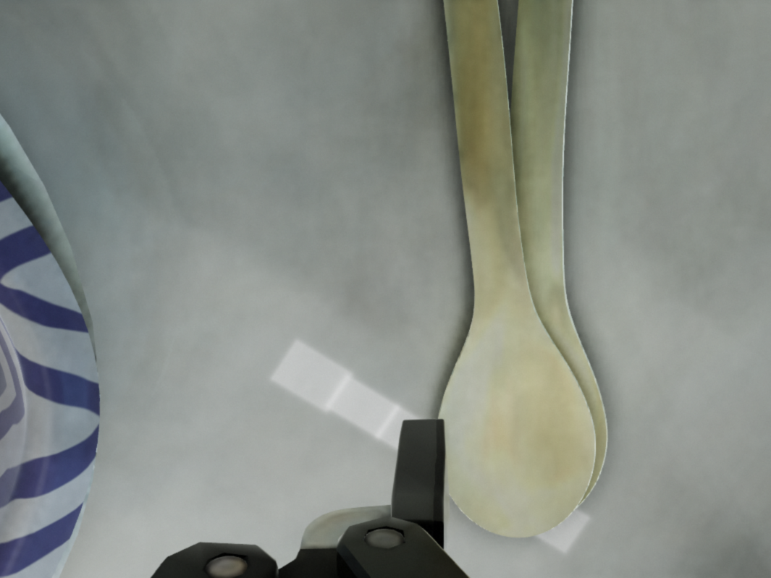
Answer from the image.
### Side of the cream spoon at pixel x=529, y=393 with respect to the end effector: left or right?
left

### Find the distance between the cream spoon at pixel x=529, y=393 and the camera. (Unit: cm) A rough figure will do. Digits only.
22

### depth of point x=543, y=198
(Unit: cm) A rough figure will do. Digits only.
20

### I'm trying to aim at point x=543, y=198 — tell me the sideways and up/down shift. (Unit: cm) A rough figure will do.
left by 1; up by 4

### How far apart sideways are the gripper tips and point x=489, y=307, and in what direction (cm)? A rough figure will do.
left by 2

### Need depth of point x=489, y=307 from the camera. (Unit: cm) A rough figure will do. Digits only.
21

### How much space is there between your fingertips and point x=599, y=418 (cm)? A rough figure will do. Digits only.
4

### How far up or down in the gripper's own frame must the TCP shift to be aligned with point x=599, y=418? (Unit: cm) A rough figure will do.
down by 1

